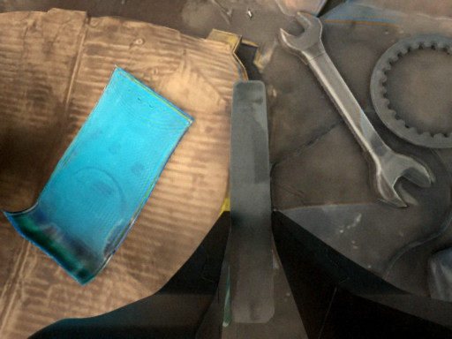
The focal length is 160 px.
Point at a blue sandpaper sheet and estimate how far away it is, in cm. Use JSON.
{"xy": [78, 235], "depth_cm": 14.3}
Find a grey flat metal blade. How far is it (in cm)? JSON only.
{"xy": [252, 108], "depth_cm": 11.0}
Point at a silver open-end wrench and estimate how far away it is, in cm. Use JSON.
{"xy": [323, 68], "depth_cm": 16.2}
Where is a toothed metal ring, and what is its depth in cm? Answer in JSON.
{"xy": [379, 71], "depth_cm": 16.3}
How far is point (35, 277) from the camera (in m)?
0.14
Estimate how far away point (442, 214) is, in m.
0.15
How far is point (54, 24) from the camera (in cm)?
16.4
